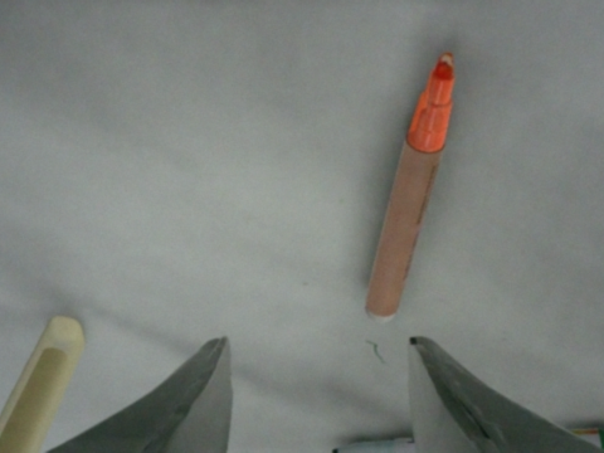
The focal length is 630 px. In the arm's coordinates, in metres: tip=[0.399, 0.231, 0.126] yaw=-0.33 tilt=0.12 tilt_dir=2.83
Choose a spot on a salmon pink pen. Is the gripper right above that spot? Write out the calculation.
Salmon pink pen: at (412, 205)
Going straight down, the gripper lands at: (344, 156)
Gap right in the image ≈ 0.021 m
Gap up in the image ≈ -0.006 m
Image right, in the arm's axes = (cos(yaw), sin(yaw)) = (cos(-0.33), sin(-0.33)) = (0.946, -0.324)
Image up, in the arm's axes = (-sin(yaw), cos(yaw)) = (0.324, 0.946)
Move = gap right × image right + gap up × image up = 0.021 × (0.946, -0.324) + (-0.006) × (0.324, 0.946) = (0.018, -0.012) m
New position = tip + move = (0.399, 0.231) + (0.018, -0.012) = (0.417, 0.219) m
Length of the move = √(0.018² + (-0.012)²) = 0.022 m
Lined up (within 0.02 m)? 0.022 ≥ 0.02, so no
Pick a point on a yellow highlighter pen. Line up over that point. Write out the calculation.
Yellow highlighter pen: at (40, 398)
Going straight down, the gripper lands at: (344, 156)
Gap right in the image ≈ -0.109 m
Gap up in the image ≈ -0.095 m
Image right, in the arm's axes = (cos(yaw), sin(yaw)) = (cos(-0.33), sin(-0.33)) = (0.946, -0.324)
Image up, in the arm's axes = (-sin(yaw), cos(yaw)) = (0.324, 0.946)
Move = gap right × image right + gap up × image up = -0.109 × (0.946, -0.324) + (-0.095) × (0.324, 0.946) = (-0.134, -0.055) m
New position = tip + move = (0.399, 0.231) + (-0.134, -0.055) = (0.265, 0.176) m
Length of the move = √((-0.134)² + (-0.055)²) = 0.145 m
Lined up to begin with (within 0.02 m)? 0.145 ≥ 0.02, so no
